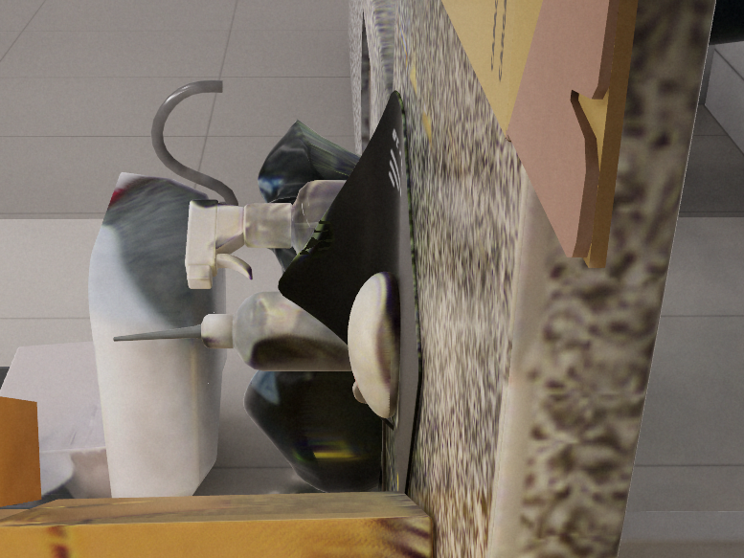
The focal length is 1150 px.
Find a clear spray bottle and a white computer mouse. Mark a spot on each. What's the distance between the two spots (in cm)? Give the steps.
Clear spray bottle: pixel (314, 201), depth: about 76.4 cm
White computer mouse: pixel (374, 319), depth: about 68.9 cm
Offset in the image plane: about 8.6 cm
Depth offset = 76.4 - 68.9 = 7.5 cm
Straight-line distance = sqrt(offset in the image plane^2 + depth offset^2) = sqrt(8.6^2 + 7.5^2) = 11.4 cm
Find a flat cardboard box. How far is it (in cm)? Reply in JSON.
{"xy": [545, 57], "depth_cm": 23.3}
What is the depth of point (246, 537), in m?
0.506
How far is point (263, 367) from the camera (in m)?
0.819
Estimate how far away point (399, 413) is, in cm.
70.1
